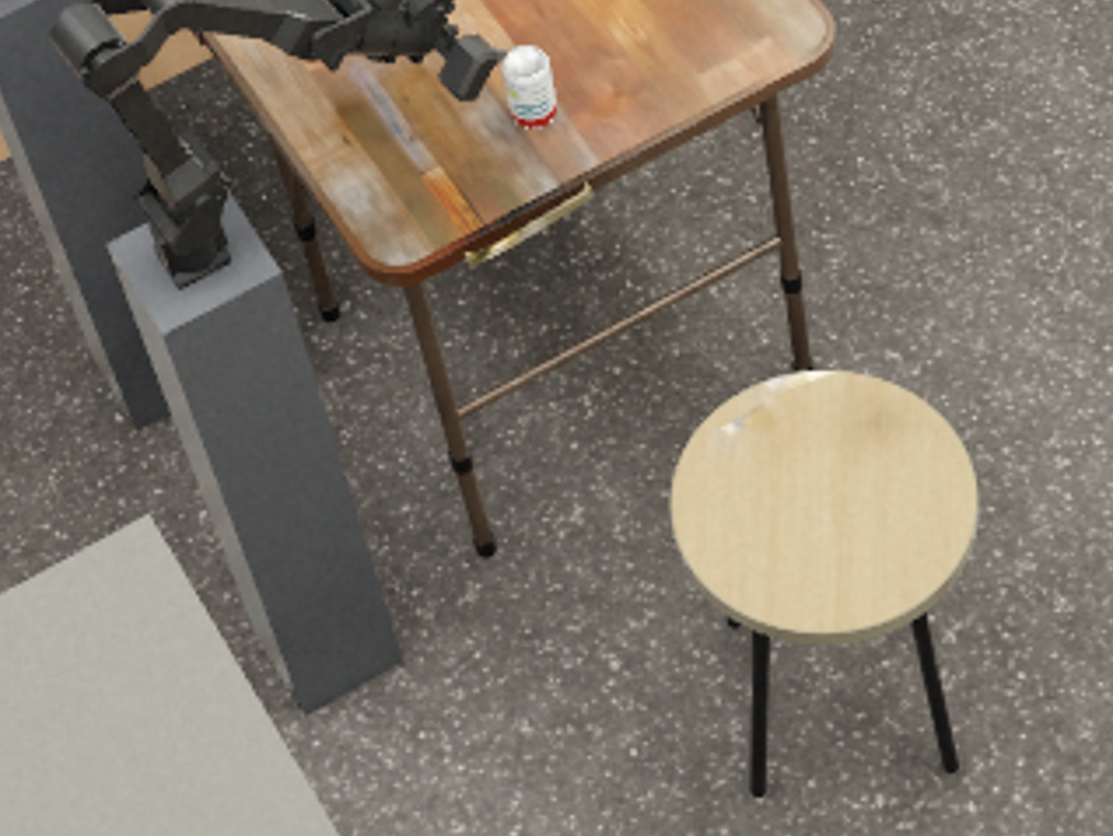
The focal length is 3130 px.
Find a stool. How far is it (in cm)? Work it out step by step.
Location: (848, 543)
Opposite edges: (703, 593), (965, 560)
Size in the image = sqrt((965 - 703)**2 + (593 - 560)**2) = 264 px
Real size ~ 28.3 cm
Depth = focal length * real size / size in the image = 3130 * 28.3 / 264 = 335.5 cm
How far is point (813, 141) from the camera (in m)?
4.31
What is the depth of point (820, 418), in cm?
350.1
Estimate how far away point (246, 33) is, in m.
3.06
